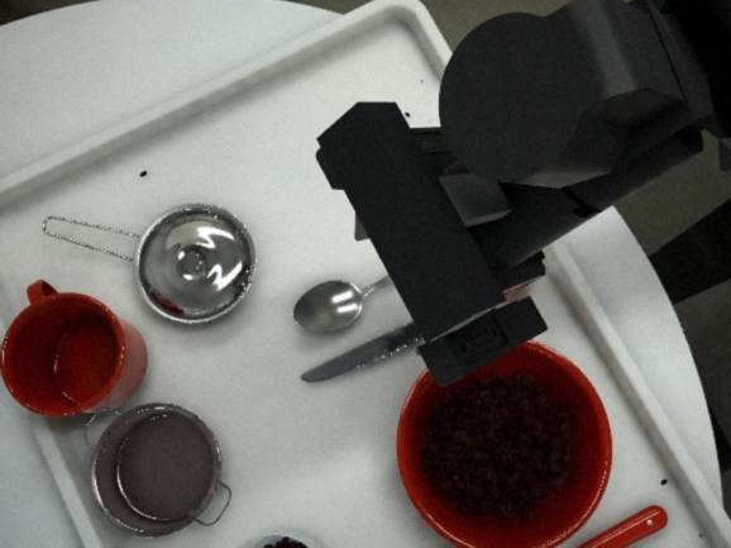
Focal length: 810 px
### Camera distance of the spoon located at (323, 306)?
679 millimeters.

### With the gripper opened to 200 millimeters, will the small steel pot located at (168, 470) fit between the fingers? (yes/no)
Yes.

